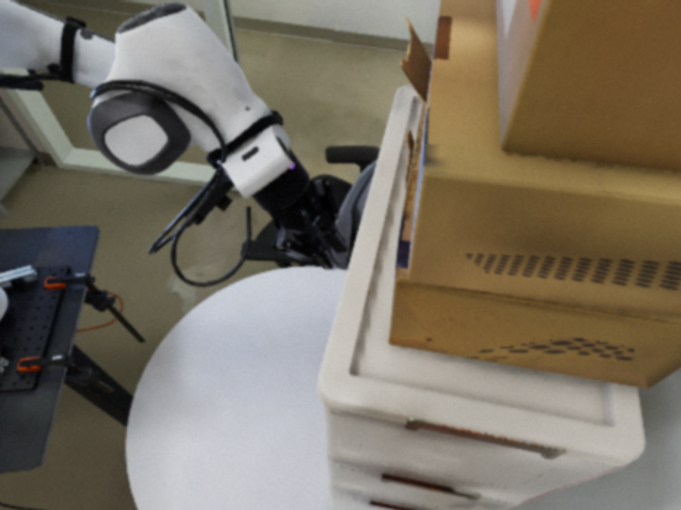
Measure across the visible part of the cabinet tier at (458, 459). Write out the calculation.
True size ≈ 27.8 cm
Edge pixels: (324, 432), (578, 483)
Size in pixels = sqrt((578 - 324)^2 + (483 - 432)^2) = 259 px
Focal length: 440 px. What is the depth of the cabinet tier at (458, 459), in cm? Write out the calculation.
Depth = focal length * true size / size in pixels = 440 * 27.8 / 259 = 47.2 cm
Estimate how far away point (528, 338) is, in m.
0.371
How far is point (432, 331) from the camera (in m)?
0.389
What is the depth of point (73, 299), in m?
1.024
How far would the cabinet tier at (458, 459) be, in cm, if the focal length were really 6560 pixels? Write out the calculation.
Depth = focal length * true size / size in pixels = 6560 * 27.8 / 259 = 704.1 cm
